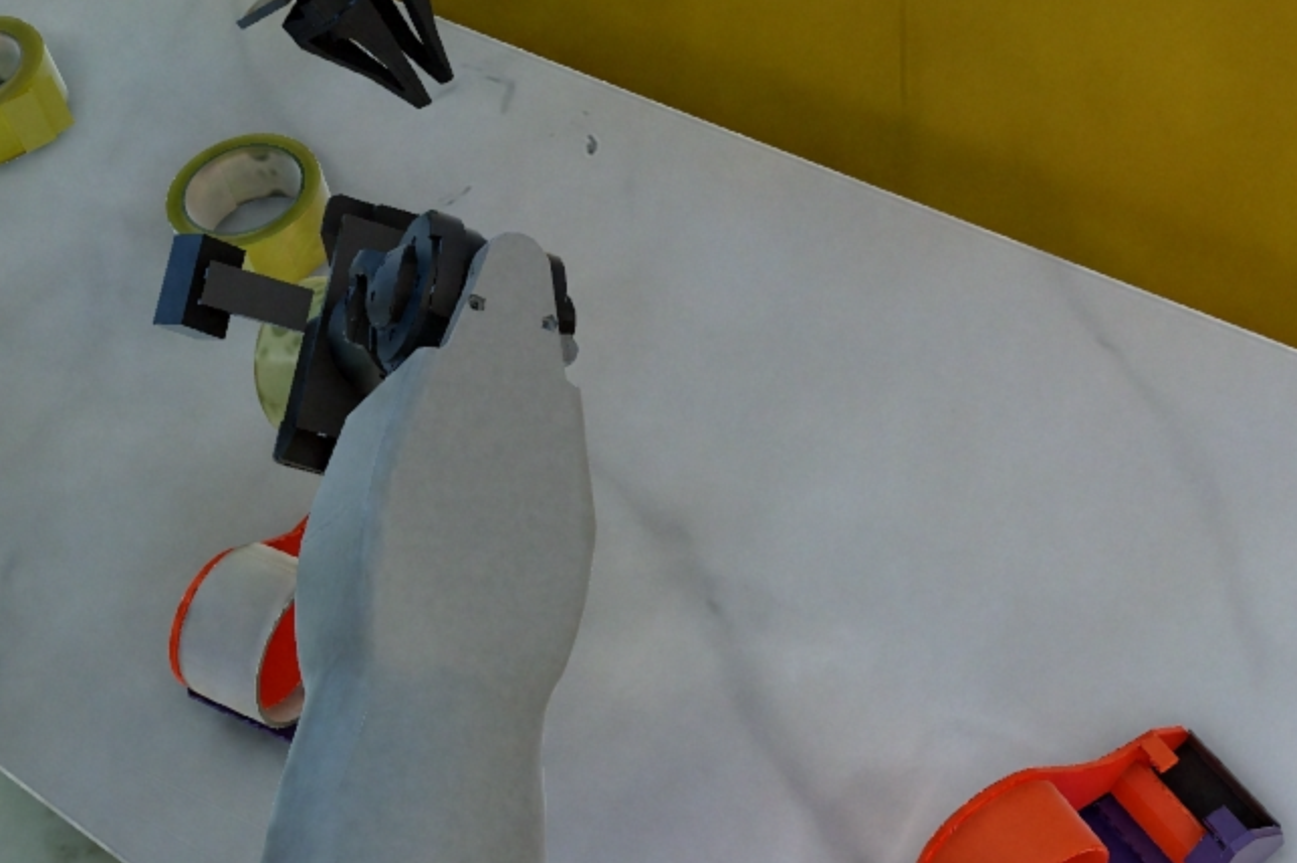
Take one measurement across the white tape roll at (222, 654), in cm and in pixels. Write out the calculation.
Real size ≈ 8.5 cm
Edges: (235, 548), (243, 713)
Size in pixels = sqrt((243 - 235)^2 + (713 - 548)^2) = 165 px
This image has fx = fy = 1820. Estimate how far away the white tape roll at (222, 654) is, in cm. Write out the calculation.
Depth = focal length * real size / size in pixels = 1820 * 8.5 / 165 = 93.8 cm
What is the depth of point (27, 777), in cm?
98.2
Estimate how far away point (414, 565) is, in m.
0.640
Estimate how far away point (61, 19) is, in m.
1.381
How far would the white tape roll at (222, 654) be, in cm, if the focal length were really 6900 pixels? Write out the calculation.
Depth = focal length * real size / size in pixels = 6900 * 8.5 / 165 = 355.5 cm
